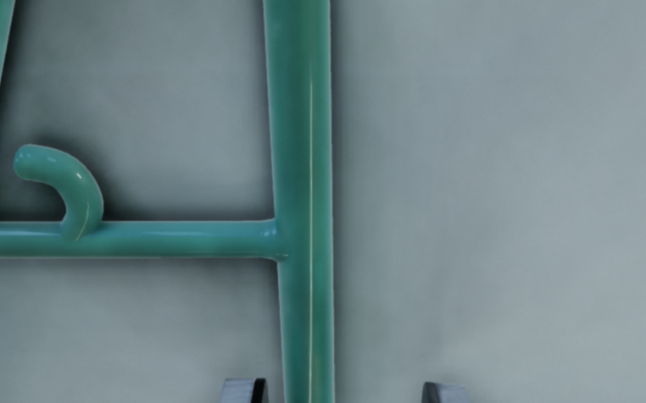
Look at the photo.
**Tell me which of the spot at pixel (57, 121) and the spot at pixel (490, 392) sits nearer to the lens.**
The spot at pixel (57, 121).

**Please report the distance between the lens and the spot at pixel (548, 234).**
104 millimeters.

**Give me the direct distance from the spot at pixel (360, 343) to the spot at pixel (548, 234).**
37 millimeters.

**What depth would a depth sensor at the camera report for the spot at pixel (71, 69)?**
94 millimeters.

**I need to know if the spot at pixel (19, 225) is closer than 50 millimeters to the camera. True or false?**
False.

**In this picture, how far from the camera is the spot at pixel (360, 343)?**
115 millimeters.

